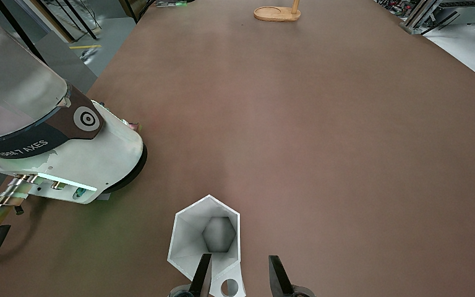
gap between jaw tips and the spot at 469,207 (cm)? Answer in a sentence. The distance separating the spot at 469,207 from the fingertips is 43.8 centimeters.
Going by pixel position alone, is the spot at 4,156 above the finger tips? Yep.
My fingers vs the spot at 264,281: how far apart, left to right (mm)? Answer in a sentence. The left/right displacement of the spot at 264,281 relative to the tool tip is 37 millimeters right.
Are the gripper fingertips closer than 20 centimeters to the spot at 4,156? nope
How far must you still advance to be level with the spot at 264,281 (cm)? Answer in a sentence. The approach-axis offset between the TCP and the spot at 264,281 is 12.0 centimeters.
